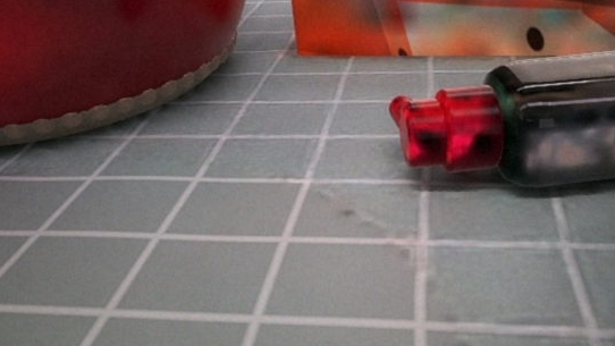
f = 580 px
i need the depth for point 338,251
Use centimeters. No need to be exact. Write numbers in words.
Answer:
twenty centimetres
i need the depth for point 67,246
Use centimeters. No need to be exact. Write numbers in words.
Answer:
twenty-two centimetres
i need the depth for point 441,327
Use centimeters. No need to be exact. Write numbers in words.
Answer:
sixteen centimetres
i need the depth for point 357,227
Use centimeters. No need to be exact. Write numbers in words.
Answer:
twenty-one centimetres
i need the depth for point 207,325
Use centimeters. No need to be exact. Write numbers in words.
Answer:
eighteen centimetres
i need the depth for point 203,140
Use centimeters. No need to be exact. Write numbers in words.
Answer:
twenty-eight centimetres
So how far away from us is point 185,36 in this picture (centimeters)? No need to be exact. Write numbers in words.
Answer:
twenty-nine centimetres
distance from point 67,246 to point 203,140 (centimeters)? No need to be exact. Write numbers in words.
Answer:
nine centimetres
